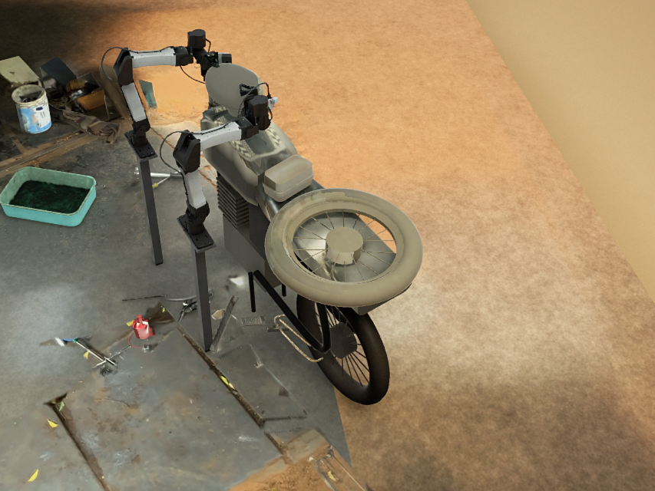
| viewer distance to the teal tray near column 23, row 197 | 4.3m |
| the beige rounded box near column 291, row 176 distance from viewpoint | 3.1m |
| nearest to cam (the spoked wheel near column 375, row 209|the brown rag near column 96, row 130) | The spoked wheel |
| camera-to-point column 66, row 263 distance | 4.0m |
| range delta point column 55, row 215 minus point column 289, row 483 | 0.9m |
| 3D dist the beige rounded box near column 291, row 176 to the spoked wheel near column 375, row 209 | 0.4m |
| measured depth of point column 343, row 453 | 3.3m |
